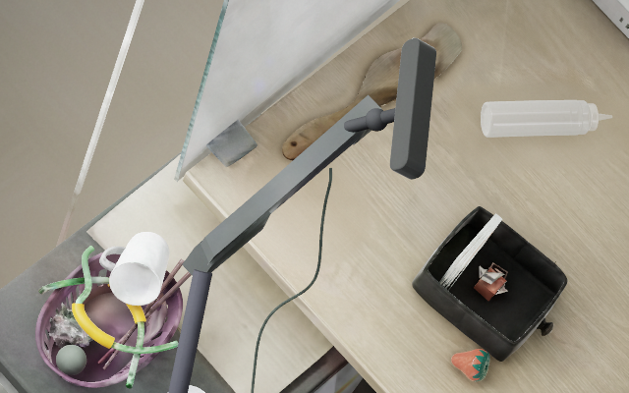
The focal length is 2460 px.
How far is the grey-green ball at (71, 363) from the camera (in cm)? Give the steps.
True size ~ 4.1 cm
Opposite edges: (71, 345), (71, 375)
Size in the image = 375 - 345 = 30 px
Distance = focal length * true size / size in the image = 2460 * 4.1 / 30 = 336.2 cm
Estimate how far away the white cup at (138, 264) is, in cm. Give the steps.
True size ~ 8.7 cm
Opposite edges: (127, 243), (155, 298)
Size in the image = sqrt((155 - 127)**2 + (298 - 243)**2) = 62 px
Distance = focal length * true size / size in the image = 2460 * 8.7 / 62 = 345.2 cm
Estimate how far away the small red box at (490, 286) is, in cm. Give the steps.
True size ~ 5.1 cm
Opposite edges: (487, 300), (497, 265)
Size in the image = sqrt((497 - 487)**2 + (300 - 265)**2) = 36 px
Distance = focal length * true size / size in the image = 2460 * 5.1 / 36 = 348.5 cm
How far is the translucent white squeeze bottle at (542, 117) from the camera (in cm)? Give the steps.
True size ~ 15.7 cm
Opposite edges: (480, 119), (591, 116)
Size in the image = sqrt((591 - 480)**2 + (119 - 116)**2) = 111 px
Distance = focal length * true size / size in the image = 2460 * 15.7 / 111 = 347.9 cm
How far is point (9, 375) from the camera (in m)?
3.402
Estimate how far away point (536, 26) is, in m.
3.591
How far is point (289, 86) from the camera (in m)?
3.498
